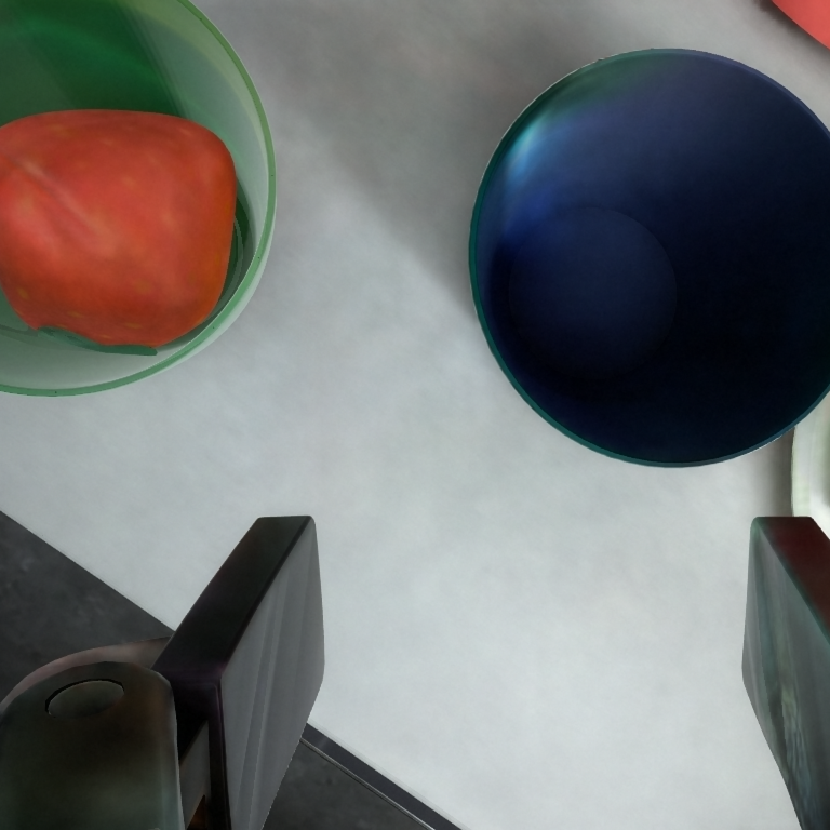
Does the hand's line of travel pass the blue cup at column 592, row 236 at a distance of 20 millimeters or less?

No

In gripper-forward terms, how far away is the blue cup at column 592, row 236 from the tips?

146 millimeters

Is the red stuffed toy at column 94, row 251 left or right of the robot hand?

Left

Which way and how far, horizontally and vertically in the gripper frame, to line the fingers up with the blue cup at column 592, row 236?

16 millimeters to the right, 29 millimeters up

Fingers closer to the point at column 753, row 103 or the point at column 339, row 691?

The point at column 753, row 103

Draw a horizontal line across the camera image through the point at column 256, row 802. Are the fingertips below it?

No

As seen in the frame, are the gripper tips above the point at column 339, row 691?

Yes

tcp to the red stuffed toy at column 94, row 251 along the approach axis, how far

77 millimeters

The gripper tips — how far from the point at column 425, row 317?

146 millimeters

